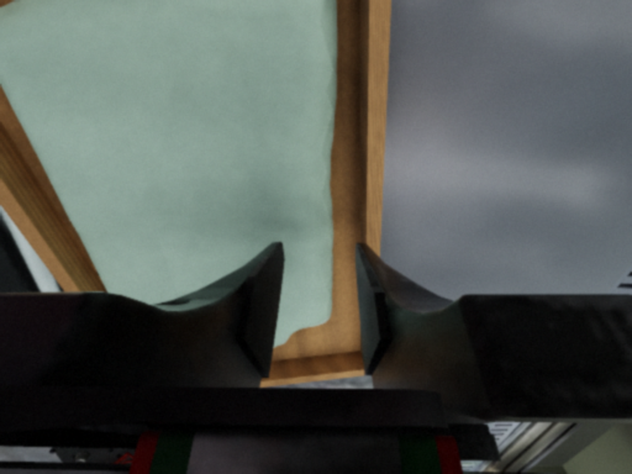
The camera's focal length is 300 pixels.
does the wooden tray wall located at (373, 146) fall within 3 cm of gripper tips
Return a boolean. false
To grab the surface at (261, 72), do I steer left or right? For the surface at (261, 72), it's left.
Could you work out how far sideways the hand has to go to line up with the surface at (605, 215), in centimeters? Roughly 19.3 cm right for the surface at (605, 215).
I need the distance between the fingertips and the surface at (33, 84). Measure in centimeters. Estimated at 13.2 cm.
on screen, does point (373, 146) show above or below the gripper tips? In the photo, point (373, 146) is above the gripper tips.
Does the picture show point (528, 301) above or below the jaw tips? Point (528, 301) appears below the jaw tips in the picture.
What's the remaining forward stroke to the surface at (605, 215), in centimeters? About 4.8 cm along the axis.
